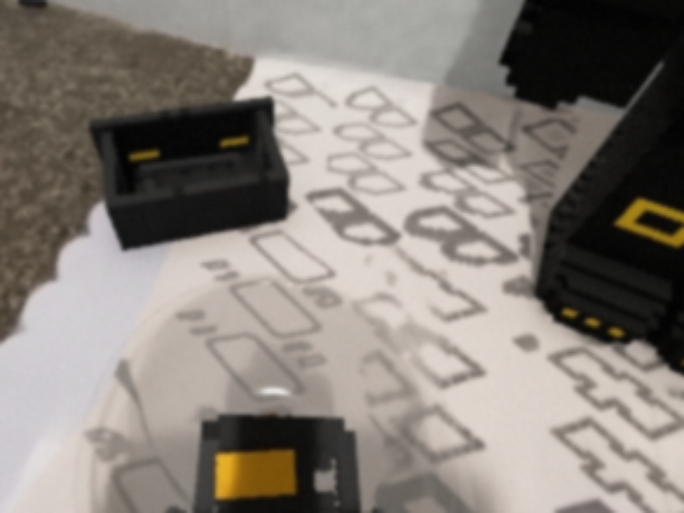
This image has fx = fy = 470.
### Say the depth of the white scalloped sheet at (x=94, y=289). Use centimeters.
about 26.9 cm

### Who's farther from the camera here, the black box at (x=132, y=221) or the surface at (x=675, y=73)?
the black box at (x=132, y=221)

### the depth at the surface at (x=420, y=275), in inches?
about 12.3 in

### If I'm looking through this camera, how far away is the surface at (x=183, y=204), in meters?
about 0.270 m

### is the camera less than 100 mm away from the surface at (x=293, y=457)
nope

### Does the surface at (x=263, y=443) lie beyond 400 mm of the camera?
nope

